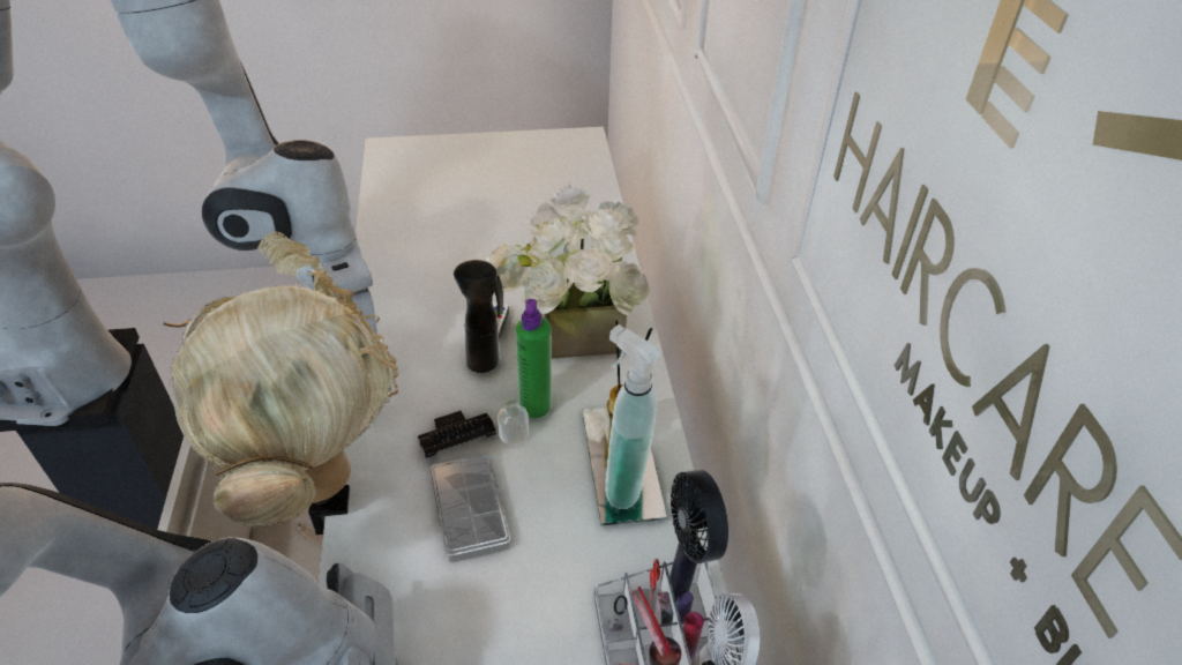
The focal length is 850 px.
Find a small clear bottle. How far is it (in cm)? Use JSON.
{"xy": [510, 431], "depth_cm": 111.5}
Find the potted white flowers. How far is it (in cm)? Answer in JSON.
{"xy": [599, 296], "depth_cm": 124.4}
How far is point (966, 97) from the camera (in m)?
0.641
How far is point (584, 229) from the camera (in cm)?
119.4
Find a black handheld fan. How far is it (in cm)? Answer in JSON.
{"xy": [688, 500], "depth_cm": 85.9}
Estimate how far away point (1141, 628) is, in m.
0.505
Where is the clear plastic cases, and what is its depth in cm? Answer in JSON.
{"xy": [456, 499], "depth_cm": 104.8}
